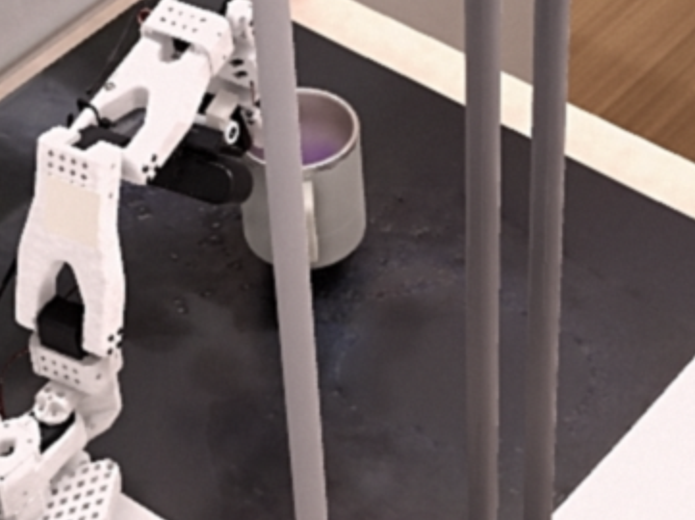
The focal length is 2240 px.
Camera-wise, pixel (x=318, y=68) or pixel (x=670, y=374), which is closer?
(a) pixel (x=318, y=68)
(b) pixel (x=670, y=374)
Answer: b
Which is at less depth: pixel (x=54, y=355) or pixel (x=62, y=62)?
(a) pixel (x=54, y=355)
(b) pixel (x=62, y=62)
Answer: a
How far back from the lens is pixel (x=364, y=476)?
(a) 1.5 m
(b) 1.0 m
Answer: a
